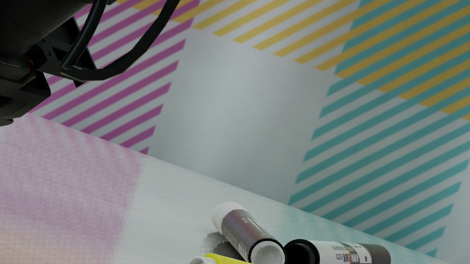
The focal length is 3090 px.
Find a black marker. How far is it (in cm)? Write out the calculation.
Location: (237, 227)
Edges: (240, 255), (266, 229)
Apparent size = sqrt((266 - 240)**2 + (255 - 229)**2) = 37 px
True size ~ 1.5 cm
Depth = focal length * true size / apparent size = 3090 * 1.5 / 37 = 125.3 cm
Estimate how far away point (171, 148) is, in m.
1.73
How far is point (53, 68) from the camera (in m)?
1.12
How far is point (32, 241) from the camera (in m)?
1.10
